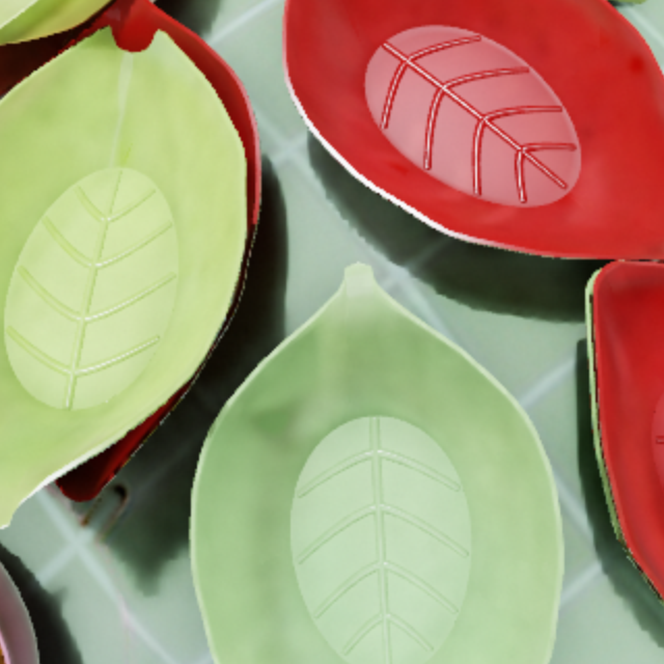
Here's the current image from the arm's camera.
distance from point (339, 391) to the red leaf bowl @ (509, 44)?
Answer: 9.6 centimetres
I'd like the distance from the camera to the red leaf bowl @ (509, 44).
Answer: 15.2 centimetres
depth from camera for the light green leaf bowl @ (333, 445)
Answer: 14.5 centimetres
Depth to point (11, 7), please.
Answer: 15.7 centimetres
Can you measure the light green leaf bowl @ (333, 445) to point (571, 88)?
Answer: 10.2 centimetres
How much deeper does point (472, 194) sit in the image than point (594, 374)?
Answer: 3.1 centimetres
